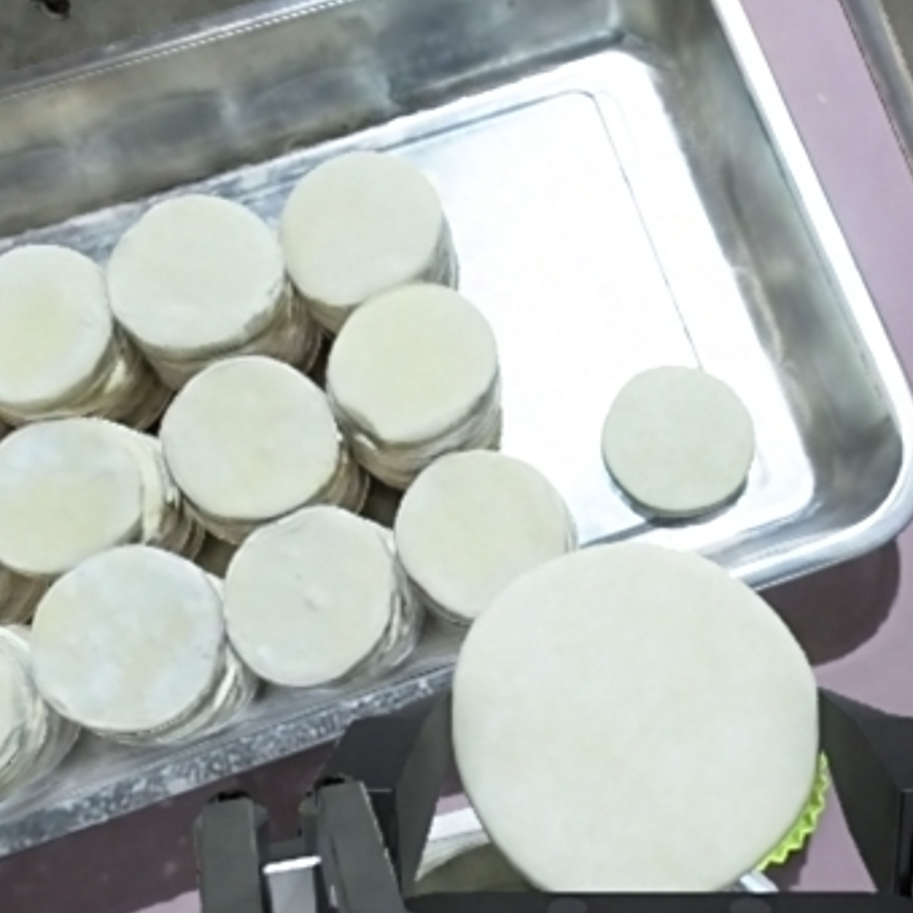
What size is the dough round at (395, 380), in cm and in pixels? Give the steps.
True size ≈ 7.1 cm
Edge pixels: (353, 423), (473, 303)
Apparent size = √((473 − 353)² + (423 − 303)²) = 170 px
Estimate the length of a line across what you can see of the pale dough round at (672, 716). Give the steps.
True size ≈ 7.2 cm
Edge pixels: (453, 716), (818, 716)
Apparent size = 818 − 453 = 365 px
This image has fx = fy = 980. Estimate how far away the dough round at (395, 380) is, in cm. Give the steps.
Distance = focal length × true size ÷ apparent size = 980 × 7.1 ÷ 170 = 40.9 cm
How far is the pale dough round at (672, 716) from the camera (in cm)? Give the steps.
Distance = focal length × true size ÷ apparent size = 980 × 7.2 ÷ 365 = 19.3 cm
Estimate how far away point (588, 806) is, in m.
0.189
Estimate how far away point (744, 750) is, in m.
0.191
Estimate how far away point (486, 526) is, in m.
0.403
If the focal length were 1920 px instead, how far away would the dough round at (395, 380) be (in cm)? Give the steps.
Distance = focal length × true size ÷ apparent size = 1920 × 7.1 ÷ 170 = 80.2 cm
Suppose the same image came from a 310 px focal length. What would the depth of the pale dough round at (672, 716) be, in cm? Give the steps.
Distance = focal length × true size ÷ apparent size = 310 × 7.2 ÷ 365 = 6.1 cm
